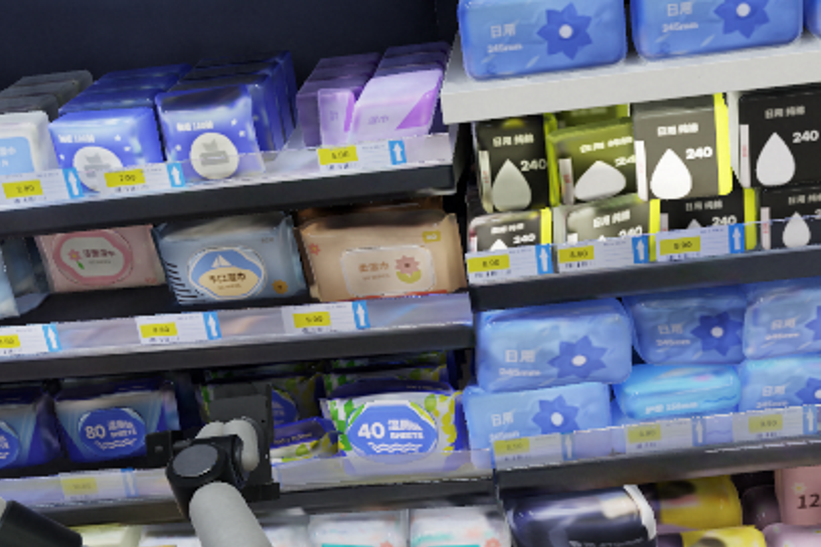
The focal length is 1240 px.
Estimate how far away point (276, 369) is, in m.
1.637
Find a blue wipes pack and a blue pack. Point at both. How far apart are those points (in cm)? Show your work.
Blue wipes pack: at (143, 411), depth ≈ 164.2 cm
Blue pack: at (508, 421), depth ≈ 152.8 cm
Difference in the image plane ≈ 47.8 cm
Depth difference = 164.2 - 152.8 = 11.4 cm
Total distance = sqrt(difference in the image plane^2 + depth difference^2) = sqrt(47.8^2 + 11.4^2) = 49.1 cm
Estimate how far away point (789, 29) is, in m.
1.307
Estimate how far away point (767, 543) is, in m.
1.577
